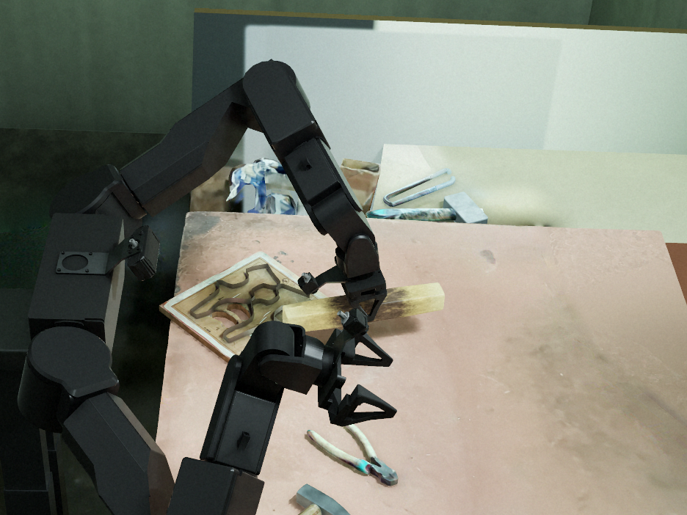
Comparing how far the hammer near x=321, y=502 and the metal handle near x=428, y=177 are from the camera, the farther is the metal handle.
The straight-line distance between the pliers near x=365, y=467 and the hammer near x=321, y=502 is 0.4 feet.
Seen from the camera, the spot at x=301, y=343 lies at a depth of 6.0 feet.
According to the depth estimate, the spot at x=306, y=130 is 7.2 feet from the camera.
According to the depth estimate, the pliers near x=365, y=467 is 6.9 feet from the camera.
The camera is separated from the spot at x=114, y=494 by 6.0 feet.
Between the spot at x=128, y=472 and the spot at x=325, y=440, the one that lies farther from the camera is the spot at x=325, y=440.
